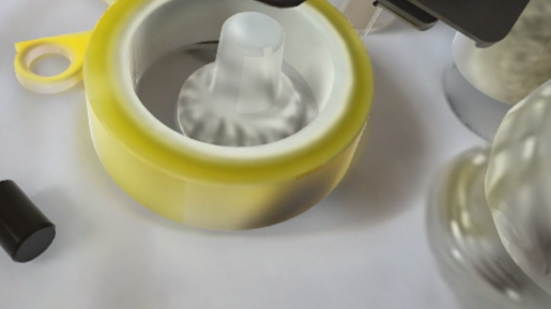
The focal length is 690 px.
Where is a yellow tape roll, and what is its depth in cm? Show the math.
Position in the image: (323, 33)
Opposite edges: (83, 65), (360, 137)
Span in the image = √((360 − 83)² + (137 − 65)²) = 286 px
True span ≈ 10.8 cm
Depth = focal length × true span / span in the image = 690 × 10.8 / 286 = 26.1 cm
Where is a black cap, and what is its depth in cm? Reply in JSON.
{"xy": [13, 210], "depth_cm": 23.7}
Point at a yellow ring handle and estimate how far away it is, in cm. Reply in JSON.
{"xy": [36, 83], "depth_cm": 29.0}
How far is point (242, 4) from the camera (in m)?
0.304
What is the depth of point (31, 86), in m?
0.291
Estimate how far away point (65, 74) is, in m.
0.295
